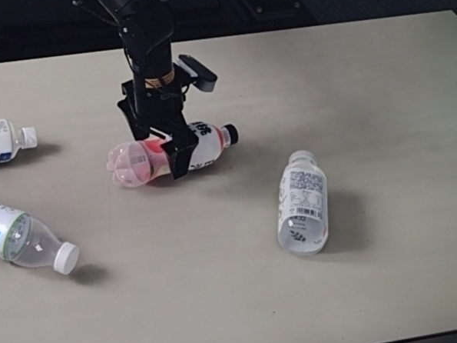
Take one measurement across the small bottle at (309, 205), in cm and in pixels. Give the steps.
Actual size: about 7.0 cm
Endpoints: (278, 205), (327, 205)
Size in pixels = 327 - 278 = 49 px
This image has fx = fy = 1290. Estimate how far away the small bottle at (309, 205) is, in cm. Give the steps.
Depth = focal length * actual size / size in pixels = 1290 * 7.0 / 49 = 184.3 cm
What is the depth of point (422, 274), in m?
1.760
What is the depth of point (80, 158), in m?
1.923
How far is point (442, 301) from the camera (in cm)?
172.0
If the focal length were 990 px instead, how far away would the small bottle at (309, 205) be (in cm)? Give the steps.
Depth = focal length * actual size / size in pixels = 990 * 7.0 / 49 = 141.4 cm
